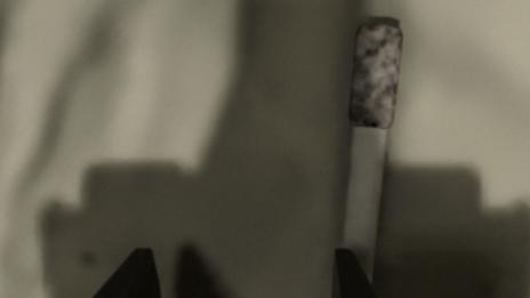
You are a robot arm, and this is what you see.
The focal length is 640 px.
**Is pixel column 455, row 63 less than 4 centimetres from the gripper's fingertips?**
no

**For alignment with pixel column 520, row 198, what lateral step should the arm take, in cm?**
right by 5.7 centimetres

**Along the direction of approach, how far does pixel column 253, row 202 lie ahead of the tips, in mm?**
17 millimetres

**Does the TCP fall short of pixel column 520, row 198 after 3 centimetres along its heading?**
no

